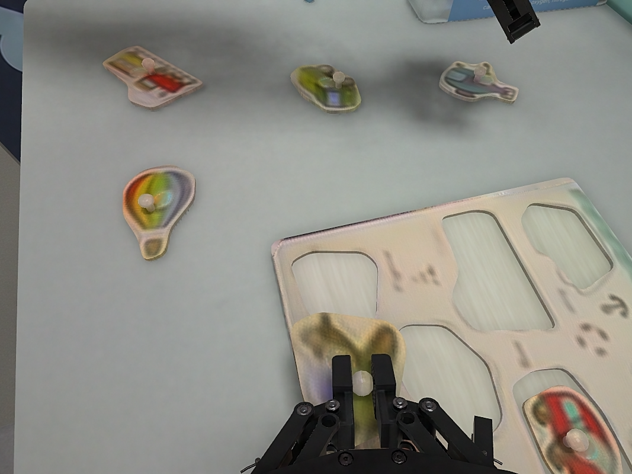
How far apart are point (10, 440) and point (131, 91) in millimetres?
626

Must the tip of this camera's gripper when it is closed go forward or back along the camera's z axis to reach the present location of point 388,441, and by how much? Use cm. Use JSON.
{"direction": "back", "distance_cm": 3.0}

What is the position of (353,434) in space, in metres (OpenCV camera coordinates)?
(0.014, 0.070, 0.144)

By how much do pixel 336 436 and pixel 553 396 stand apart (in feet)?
0.439

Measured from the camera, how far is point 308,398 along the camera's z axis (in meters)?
0.177

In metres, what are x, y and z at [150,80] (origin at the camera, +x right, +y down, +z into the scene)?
(-0.135, -0.129, 0.346)

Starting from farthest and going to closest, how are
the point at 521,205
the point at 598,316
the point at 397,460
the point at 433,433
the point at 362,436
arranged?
the point at 521,205 > the point at 598,316 > the point at 362,436 > the point at 433,433 > the point at 397,460

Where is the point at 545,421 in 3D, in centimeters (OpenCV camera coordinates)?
(11.6, 9.4, 20.3)

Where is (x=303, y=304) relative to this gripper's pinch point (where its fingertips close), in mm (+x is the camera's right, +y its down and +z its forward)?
(-26, -18, 63)

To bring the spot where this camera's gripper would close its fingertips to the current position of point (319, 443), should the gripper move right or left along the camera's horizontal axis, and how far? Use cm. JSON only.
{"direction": "left", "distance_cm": 1.8}

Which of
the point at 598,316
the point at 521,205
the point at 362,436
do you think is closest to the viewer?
the point at 362,436

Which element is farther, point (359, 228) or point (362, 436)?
point (359, 228)

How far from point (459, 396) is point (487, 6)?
358 mm

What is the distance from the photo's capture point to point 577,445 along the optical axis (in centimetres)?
18.6

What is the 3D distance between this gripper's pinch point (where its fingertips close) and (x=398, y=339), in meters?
0.022

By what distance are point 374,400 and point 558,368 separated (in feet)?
0.399

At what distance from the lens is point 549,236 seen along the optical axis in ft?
0.856

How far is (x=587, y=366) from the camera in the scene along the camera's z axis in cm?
21.6

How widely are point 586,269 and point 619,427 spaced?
0.299ft

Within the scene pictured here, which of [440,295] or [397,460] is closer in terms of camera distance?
[397,460]

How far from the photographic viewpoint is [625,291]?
23.7cm

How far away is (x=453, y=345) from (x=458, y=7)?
319 millimetres

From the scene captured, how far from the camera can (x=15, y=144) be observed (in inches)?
23.63

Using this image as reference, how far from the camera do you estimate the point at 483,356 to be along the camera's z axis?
220 mm

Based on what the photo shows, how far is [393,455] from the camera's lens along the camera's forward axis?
0.123 m

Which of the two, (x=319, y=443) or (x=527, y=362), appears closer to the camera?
(x=319, y=443)

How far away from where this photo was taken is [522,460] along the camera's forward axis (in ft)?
0.637
